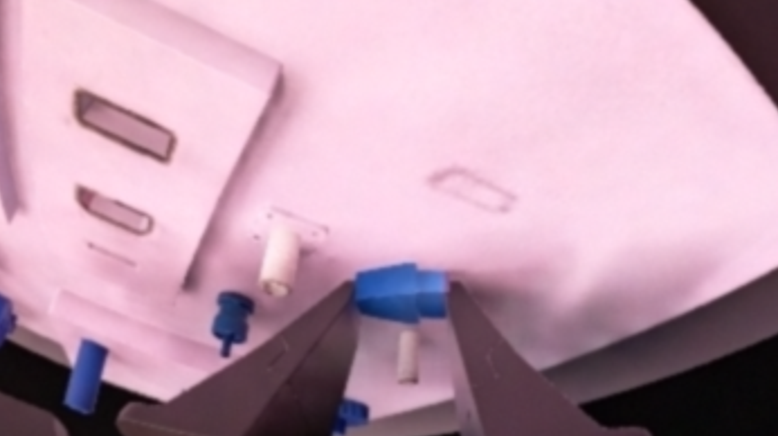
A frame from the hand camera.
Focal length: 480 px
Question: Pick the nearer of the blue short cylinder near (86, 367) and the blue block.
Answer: The blue block.

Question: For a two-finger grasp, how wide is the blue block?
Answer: Around 2.6 cm.

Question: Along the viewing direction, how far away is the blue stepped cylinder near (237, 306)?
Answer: Around 15.0 cm.

